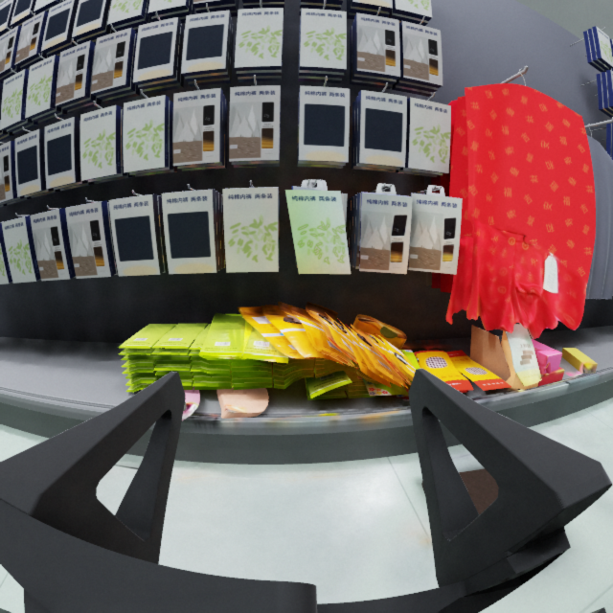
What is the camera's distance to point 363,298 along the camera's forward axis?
105.1 cm

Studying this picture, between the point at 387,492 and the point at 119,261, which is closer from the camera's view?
the point at 387,492

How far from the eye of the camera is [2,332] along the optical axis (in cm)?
96.6

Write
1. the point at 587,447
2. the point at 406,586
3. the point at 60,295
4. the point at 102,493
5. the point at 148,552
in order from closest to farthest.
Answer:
the point at 148,552
the point at 406,586
the point at 102,493
the point at 587,447
the point at 60,295

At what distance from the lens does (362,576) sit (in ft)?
1.23

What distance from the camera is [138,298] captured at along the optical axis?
3.255 feet

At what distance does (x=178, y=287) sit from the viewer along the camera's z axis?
39.20 inches

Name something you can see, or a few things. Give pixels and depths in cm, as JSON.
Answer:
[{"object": "yellow packet", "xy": [485, 382], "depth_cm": 70.8}, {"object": "blue white box", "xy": [427, 245], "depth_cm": 74.0}, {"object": "leaf patterned box", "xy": [323, 229], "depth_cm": 69.8}]

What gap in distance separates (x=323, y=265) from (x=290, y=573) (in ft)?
2.13

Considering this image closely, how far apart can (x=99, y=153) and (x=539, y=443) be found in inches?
38.42

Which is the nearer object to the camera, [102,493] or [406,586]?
[406,586]

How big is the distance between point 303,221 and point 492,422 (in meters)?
0.67

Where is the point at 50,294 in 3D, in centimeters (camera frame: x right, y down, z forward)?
(-104.2, -4.9, 95.5)

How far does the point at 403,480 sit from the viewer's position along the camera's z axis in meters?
0.61

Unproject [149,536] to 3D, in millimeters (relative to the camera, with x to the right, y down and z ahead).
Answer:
(-51, 74, 71)

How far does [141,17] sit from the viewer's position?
568mm

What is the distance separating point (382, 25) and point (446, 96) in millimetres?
432

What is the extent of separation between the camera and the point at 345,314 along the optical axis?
1.06 meters
